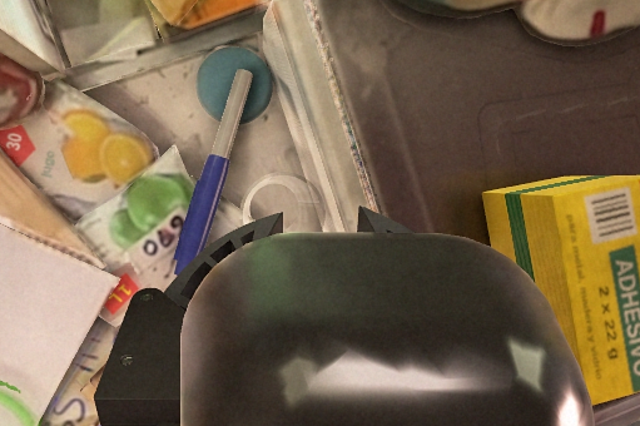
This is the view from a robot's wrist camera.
Operator: Before the grasp: does the fruit drink packet @ (74, 135) fit within a 5 inches grip aperture?
A. No B. Yes
Robot: B
Operator: The fruit drink packet @ (74, 135) is how far from the camera?
A. 12 inches B. 5 inches C. 8 inches D. 3 inches
Robot: A
